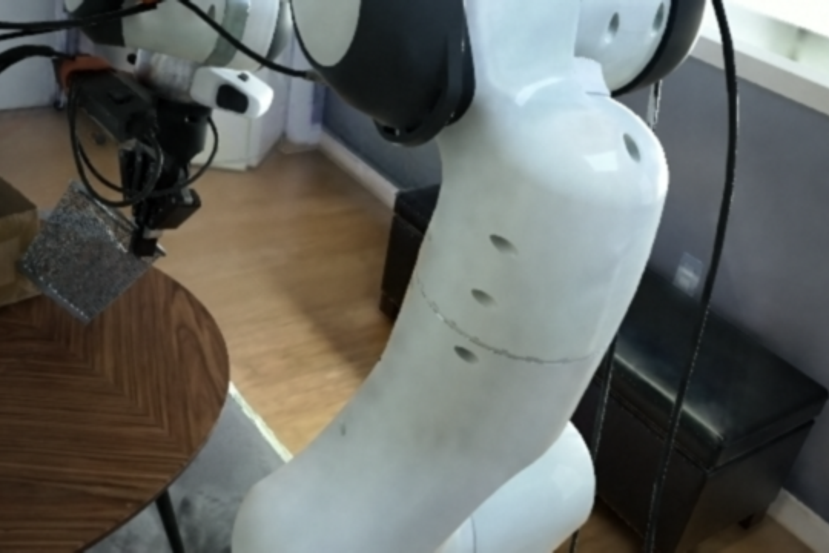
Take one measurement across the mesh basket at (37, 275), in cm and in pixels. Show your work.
True size: about 11.3 cm
Edges: (49, 299), (122, 211)
Apparent size = sqrt((122 - 49)^2 + (299 - 211)^2) = 114 px
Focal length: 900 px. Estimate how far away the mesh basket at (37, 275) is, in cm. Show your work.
Depth = focal length * true size / apparent size = 900 * 11.3 / 114 = 89.2 cm
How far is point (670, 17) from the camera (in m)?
0.439
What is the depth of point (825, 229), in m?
2.075
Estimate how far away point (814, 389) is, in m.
2.073
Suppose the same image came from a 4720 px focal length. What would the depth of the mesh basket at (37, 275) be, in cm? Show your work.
Depth = focal length * true size / apparent size = 4720 * 11.3 / 114 = 467.9 cm
